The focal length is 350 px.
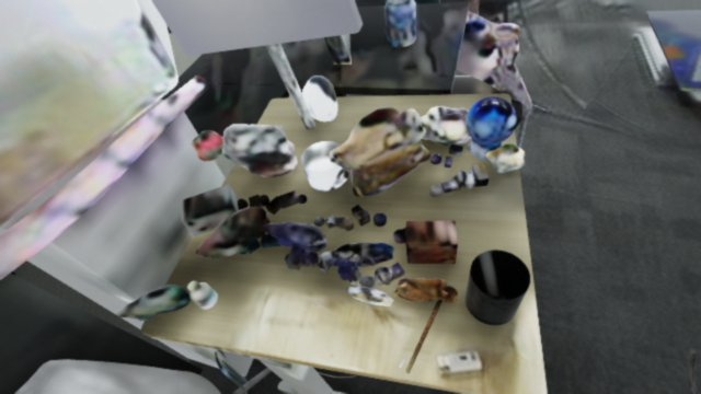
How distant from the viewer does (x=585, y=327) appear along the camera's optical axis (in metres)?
1.234

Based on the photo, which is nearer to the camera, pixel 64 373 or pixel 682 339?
pixel 64 373

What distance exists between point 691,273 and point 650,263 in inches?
4.91

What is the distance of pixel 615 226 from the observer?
4.797 feet

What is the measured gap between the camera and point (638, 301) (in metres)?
1.261

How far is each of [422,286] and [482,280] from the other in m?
0.108

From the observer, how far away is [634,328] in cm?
120.7

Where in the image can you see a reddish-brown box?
[431, 235]

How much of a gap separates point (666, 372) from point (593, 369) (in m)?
0.209

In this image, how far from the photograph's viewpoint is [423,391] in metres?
1.189

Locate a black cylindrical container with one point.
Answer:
(509, 282)

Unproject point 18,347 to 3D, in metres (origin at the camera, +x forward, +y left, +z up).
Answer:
(0.615, 0.577, -0.262)

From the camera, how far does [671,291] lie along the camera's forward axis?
49.76 inches

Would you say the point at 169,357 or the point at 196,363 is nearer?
the point at 169,357

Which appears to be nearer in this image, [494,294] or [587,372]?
[494,294]

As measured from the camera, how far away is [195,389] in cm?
80.3

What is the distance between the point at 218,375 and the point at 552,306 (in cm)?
126.4

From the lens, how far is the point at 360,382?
4.058 ft

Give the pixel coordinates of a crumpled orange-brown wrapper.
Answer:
(422,293)

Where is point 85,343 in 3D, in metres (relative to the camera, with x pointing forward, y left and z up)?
(0.724, 0.541, -0.299)
